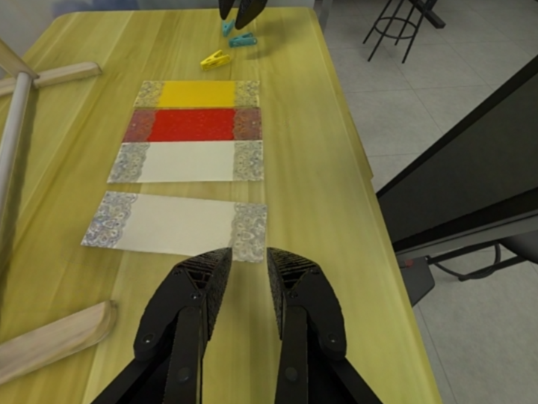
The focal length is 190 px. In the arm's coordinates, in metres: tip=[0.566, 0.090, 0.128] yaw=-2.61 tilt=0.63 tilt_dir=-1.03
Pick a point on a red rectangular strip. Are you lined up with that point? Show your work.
Red rectangular strip: pixel (164, 129)
Spot straight below the gripper: (251, 262)
Gap right in the picture ~ -0.133 m
Gap up in the picture ~ 0.196 m
Picture right, in the arm's axes = (cos(yaw), sin(yaw)) = (cos(-2.61), sin(-2.61)) = (-0.862, -0.507)
Picture up, in the arm's axes = (-sin(yaw), cos(yaw)) = (0.507, -0.862)
Move = gap right * picture right + gap up * picture up = -0.133 * (-0.862, -0.507) + 0.196 * (0.507, -0.862) = (0.214, -0.102) m
Target = tip + move = (0.566, 0.090) + (0.214, -0.102) = (0.780, -0.012) m
Distance to move = sqrt(0.214**2 + (-0.102)**2) = 0.237 m
Lined up (within 0.02 m)? 0.237 >= 0.02, so no
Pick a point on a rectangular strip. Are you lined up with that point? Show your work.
Rectangular strip: pixel (211, 219)
Spot straight below the gripper: (251, 262)
Gap right in the picture ~ -0.048 m
Gap up in the picture ~ 0.048 m
Picture right, in the arm's axes = (cos(yaw), sin(yaw)) = (cos(-2.61), sin(-2.61)) = (-0.862, -0.507)
Picture up, in the arm's axes = (-sin(yaw), cos(yaw)) = (0.507, -0.862)
Move = gap right * picture right + gap up * picture up = -0.048 * (-0.862, -0.507) + 0.048 * (0.507, -0.862) = (0.066, -0.017) m
Target = tip + move = (0.566, 0.090) + (0.066, -0.017) = (0.632, 0.073) m
Distance to move = sqrt(0.066**2 + (-0.017)**2) = 0.068 m
Lined up (within 0.02 m)? 0.068 >= 0.02, so no
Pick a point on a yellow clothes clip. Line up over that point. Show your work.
Yellow clothes clip: pixel (206, 65)
Spot straight below the gripper: (251, 262)
Gap right in the picture ~ -0.084 m
Gap up in the picture ~ 0.348 m
Picture right, in the arm's axes = (cos(yaw), sin(yaw)) = (cos(-2.61), sin(-2.61)) = (-0.862, -0.507)
Picture up, in the arm's axes = (-sin(yaw), cos(yaw)) = (0.507, -0.862)
Move = gap right * picture right + gap up * picture up = -0.084 * (-0.862, -0.507) + 0.348 * (0.507, -0.862) = (0.249, -0.257) m
Target = tip + move = (0.566, 0.090) + (0.249, -0.257) = (0.815, -0.167) m
Distance to move = sqrt(0.249**2 + (-0.257)**2) = 0.358 m
Lined up before moving (within 0.02 m)? 0.358 >= 0.02, so no
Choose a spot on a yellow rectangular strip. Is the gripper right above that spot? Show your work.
Yellow rectangular strip: pixel (217, 93)
Spot straight below the gripper: (251, 262)
Gap right in the picture ~ -0.060 m
Gap up in the picture ~ 0.277 m
Picture right, in the arm's axes = (cos(yaw), sin(yaw)) = (cos(-2.61), sin(-2.61)) = (-0.862, -0.507)
Picture up, in the arm's axes = (-sin(yaw), cos(yaw)) = (0.507, -0.862)
Move = gap right * picture right + gap up * picture up = -0.060 * (-0.862, -0.507) + 0.277 * (0.507, -0.862) = (0.192, -0.208) m
Target = tip + move = (0.566, 0.090) + (0.192, -0.208) = (0.758, -0.118) m
Distance to move = sqrt(0.192**2 + (-0.208)**2) = 0.283 m
Lined up (within 0.02 m)? 0.283 >= 0.02, so no
